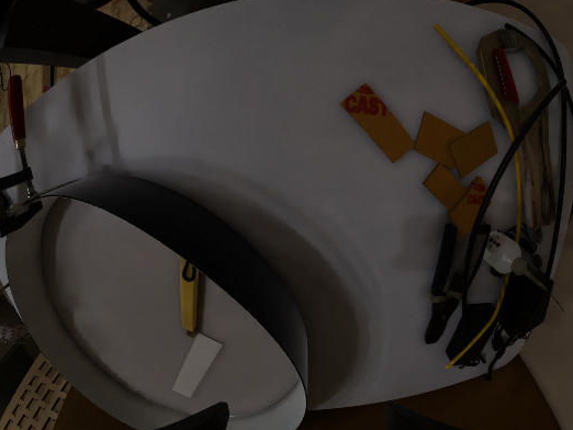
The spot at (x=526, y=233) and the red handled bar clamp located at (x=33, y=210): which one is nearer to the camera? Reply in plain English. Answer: That's the red handled bar clamp located at (x=33, y=210).
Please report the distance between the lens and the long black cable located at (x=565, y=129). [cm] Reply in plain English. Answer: 16.8 cm or so.
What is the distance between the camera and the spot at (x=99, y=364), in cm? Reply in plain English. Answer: Roughly 38.9 cm.
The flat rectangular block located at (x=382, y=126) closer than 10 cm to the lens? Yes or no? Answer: no
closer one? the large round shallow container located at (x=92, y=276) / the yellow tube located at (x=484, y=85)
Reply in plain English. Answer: That would be the yellow tube.
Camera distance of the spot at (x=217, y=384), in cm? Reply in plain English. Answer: 35.7 cm or so.
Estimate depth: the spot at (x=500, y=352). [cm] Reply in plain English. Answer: About 29.5 cm.
